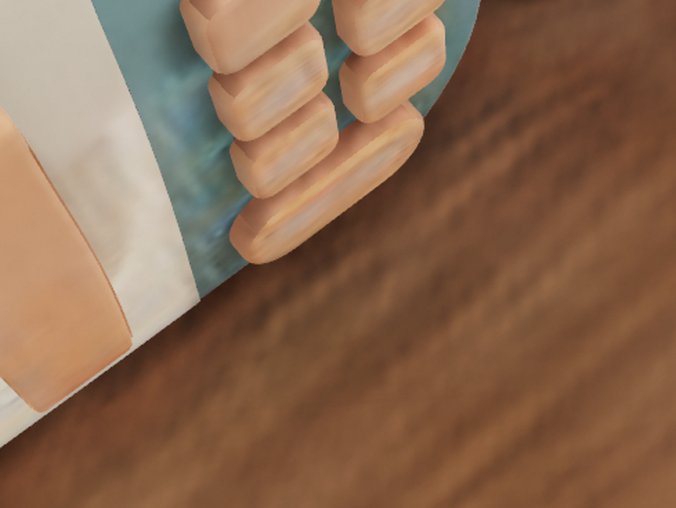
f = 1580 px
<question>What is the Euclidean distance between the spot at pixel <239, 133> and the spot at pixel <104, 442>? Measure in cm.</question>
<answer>About 8.3 cm.</answer>
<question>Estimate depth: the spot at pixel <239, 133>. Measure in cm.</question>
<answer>It's about 22.6 cm away.</answer>
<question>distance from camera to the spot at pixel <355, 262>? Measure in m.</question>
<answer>Looks like 0.295 m.</answer>
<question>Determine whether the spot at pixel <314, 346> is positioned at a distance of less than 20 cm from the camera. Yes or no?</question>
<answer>No</answer>
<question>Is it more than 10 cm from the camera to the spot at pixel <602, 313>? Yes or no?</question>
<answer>Yes</answer>
